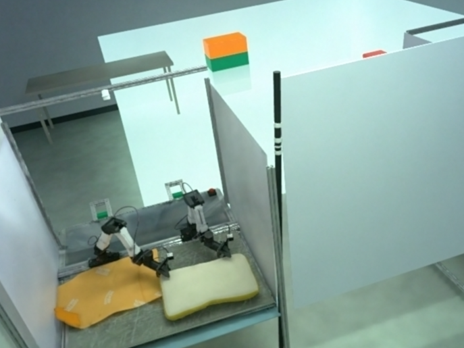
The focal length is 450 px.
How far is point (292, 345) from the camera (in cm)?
314.7
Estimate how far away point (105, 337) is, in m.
2.400
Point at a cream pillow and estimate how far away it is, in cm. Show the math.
Pixel: (237, 276)
Opposite edges: (162, 298), (252, 272)
Size in pixels = sqrt((252 - 162)^2 + (298 - 272)^2) = 94 px
Real size: about 52.3 cm
Depth = focal length * real size / size in pixels = 450 * 52.3 / 94 = 250.4 cm
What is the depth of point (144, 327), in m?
2.426
